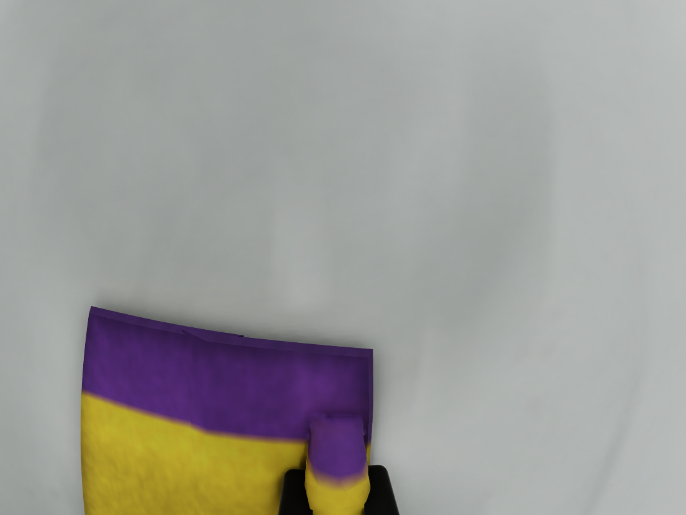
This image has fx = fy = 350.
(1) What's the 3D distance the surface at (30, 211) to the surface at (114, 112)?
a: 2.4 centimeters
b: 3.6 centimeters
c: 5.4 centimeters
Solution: b
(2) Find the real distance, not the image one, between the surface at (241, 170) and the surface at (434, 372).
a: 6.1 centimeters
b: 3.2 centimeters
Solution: a
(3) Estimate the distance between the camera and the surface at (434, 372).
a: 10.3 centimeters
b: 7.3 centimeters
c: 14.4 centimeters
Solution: b
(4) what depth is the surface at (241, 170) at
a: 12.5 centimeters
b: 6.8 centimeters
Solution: b
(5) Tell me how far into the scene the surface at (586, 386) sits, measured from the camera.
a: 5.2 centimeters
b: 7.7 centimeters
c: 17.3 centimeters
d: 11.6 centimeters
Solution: b
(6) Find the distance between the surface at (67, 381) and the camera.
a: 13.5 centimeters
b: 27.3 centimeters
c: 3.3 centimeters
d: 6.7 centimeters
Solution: d
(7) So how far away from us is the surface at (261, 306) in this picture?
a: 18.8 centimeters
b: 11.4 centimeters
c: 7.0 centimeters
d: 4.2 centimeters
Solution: c
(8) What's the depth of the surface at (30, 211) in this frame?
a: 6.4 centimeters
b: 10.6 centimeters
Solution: a
